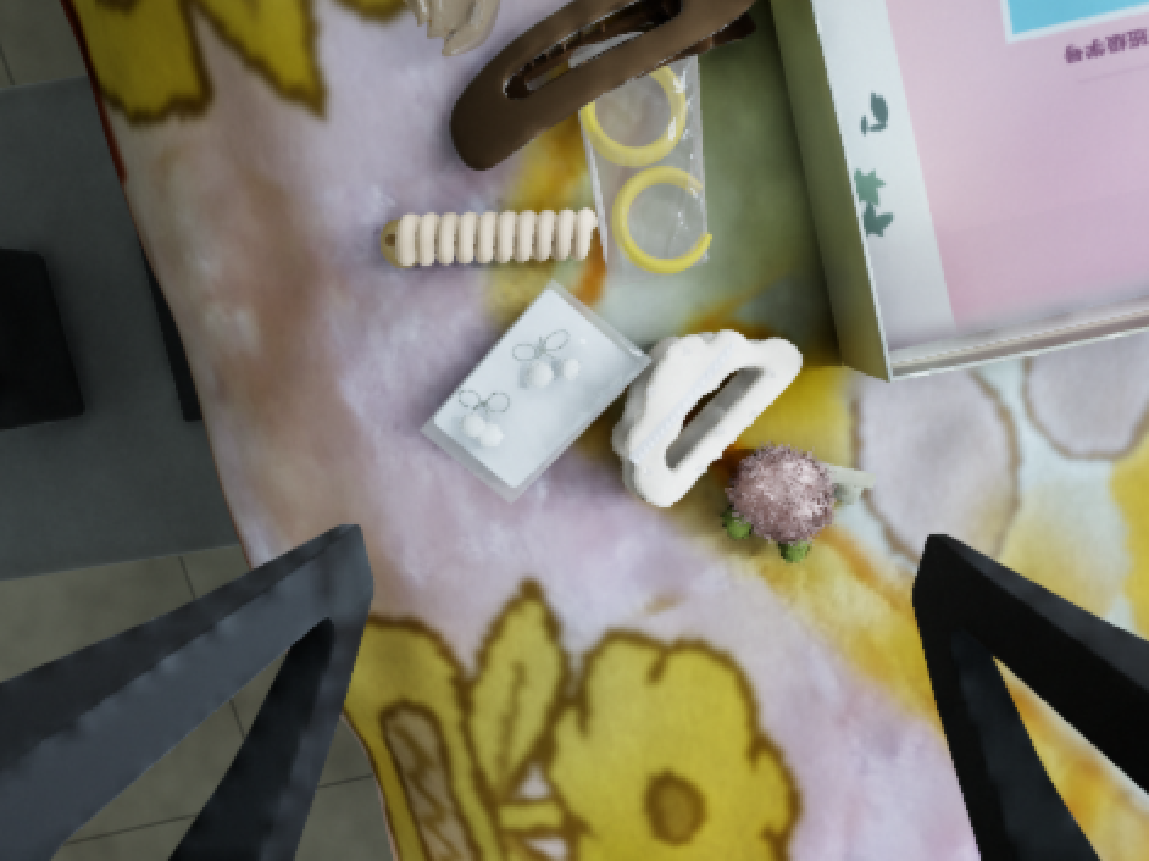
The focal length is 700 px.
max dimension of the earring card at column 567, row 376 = 3 inches
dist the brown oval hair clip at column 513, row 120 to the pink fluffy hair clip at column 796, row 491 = 6 inches
